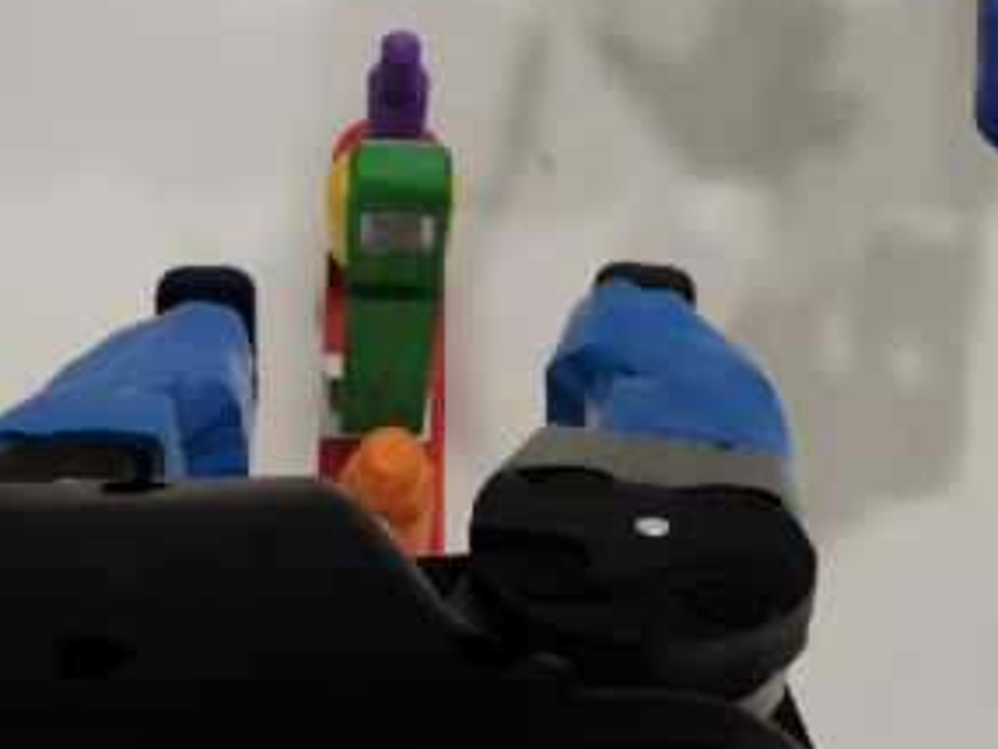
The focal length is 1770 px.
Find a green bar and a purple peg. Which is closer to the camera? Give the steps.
Green bar: at (414, 211), depth ≈ 27.3 cm
Purple peg: at (407, 113), depth ≈ 31.4 cm
Comparison: 27.3 < 31.4
Answer: green bar
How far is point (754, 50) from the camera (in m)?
0.405
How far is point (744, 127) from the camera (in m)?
0.394
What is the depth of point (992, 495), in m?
0.351
